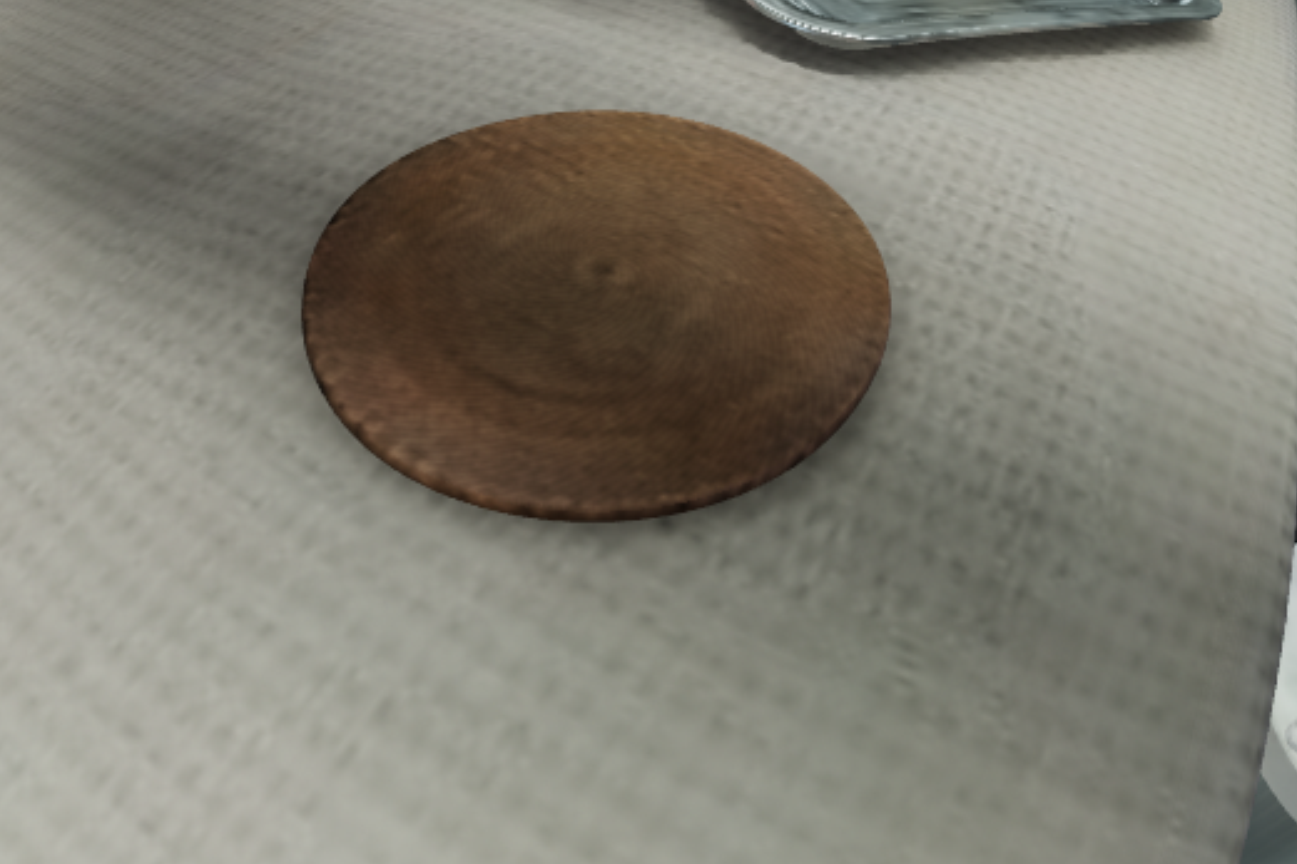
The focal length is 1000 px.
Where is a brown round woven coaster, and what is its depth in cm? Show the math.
Pixel: (436, 282)
Edges: (301, 316), (891, 316)
Size in pixels = 891 − 301 = 590 px
Physical size ≈ 15.1 cm
Depth = focal length × physical size ÷ size in pixels = 1000 × 15.1 ÷ 590 = 25.6 cm
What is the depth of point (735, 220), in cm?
27.5
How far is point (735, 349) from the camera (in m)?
0.241
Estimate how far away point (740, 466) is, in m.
0.217
